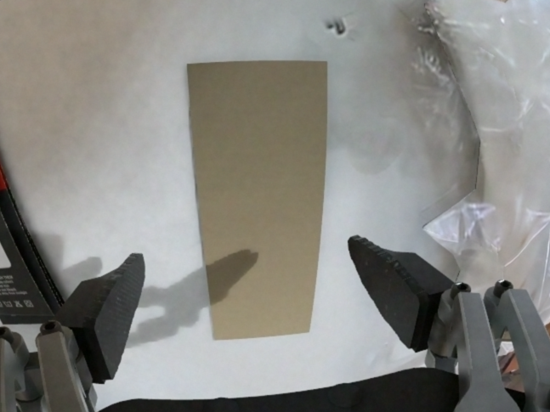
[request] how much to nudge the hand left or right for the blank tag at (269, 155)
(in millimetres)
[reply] 14 mm to the right.
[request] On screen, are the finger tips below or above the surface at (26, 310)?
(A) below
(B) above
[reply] B
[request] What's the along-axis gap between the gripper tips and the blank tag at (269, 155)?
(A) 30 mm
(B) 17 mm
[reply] A
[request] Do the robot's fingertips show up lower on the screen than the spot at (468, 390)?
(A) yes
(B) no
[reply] B
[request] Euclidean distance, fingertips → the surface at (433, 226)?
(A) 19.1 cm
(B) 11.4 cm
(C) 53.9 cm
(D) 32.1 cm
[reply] B
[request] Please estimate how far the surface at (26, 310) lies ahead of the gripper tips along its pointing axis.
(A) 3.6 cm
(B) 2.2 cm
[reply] A
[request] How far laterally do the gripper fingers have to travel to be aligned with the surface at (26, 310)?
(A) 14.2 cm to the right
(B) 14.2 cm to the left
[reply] B
